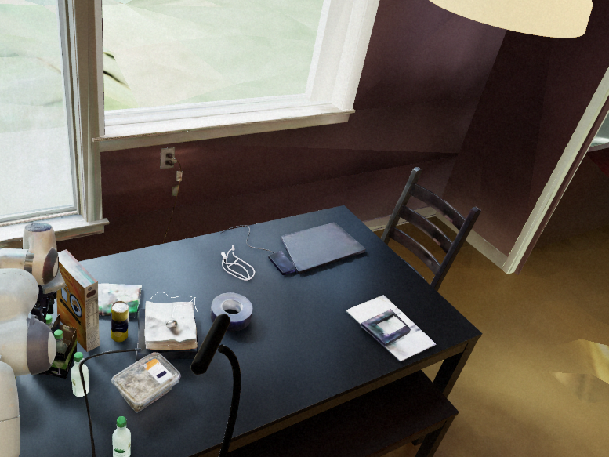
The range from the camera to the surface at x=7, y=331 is 1.1 metres.
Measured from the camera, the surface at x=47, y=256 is 1.5 metres away.
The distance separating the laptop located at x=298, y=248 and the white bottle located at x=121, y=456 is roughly 1.2 metres.
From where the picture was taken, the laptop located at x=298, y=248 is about 2.5 metres away.
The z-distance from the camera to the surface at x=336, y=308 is 2.3 metres.
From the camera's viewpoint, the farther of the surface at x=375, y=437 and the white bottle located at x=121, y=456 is the surface at x=375, y=437.
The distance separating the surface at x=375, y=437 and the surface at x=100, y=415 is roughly 1.0 metres.
